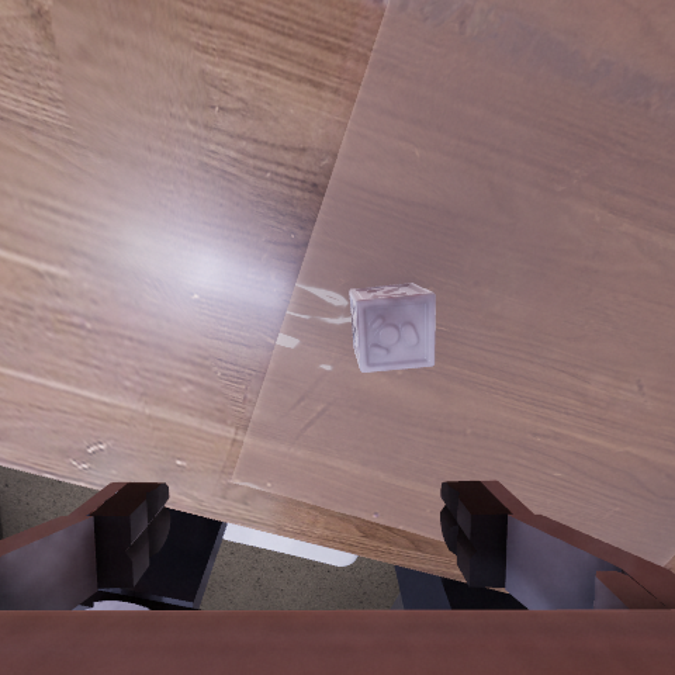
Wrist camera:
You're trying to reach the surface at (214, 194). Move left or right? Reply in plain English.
Left, judging by the image.
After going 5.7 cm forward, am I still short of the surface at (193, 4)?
yep
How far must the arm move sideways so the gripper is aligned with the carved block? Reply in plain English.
5.0 cm to the right to line up with the carved block.
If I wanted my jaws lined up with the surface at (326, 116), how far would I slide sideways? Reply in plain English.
0.8 cm to the right.
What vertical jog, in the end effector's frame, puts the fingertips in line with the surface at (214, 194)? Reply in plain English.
The TCP, moving up or down in the tool frame to center on the surface at (214, 194), needs to go 14.7 cm up.
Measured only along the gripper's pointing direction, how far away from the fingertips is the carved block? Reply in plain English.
11.8 cm ahead.
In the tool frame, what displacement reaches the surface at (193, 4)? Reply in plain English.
In the end effector's own frame, reaching the surface at (193, 4) takes a move of 7.8 cm to the left, 25.6 cm up and 12.3 cm forward.
